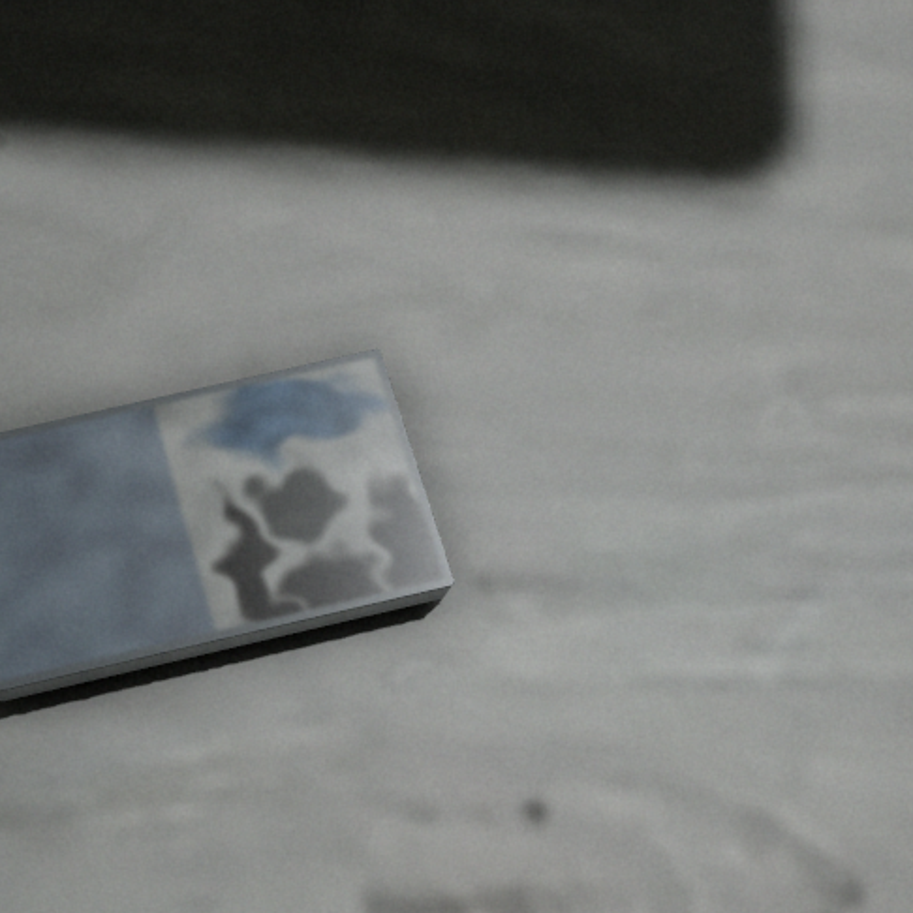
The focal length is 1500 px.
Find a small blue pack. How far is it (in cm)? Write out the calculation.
Position in the image: (209, 566)
Edge pixels: (164, 396), (223, 649)
Size in pixels = sqrt((223 - 164)^2 + (649 - 396)^2) = 260 px
True size: about 4.9 cm
Depth = focal length * true size / size in pixels = 1500 * 4.9 / 260 = 28.3 cm
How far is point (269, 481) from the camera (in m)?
0.282
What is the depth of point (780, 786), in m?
0.300
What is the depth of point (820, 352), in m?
0.324
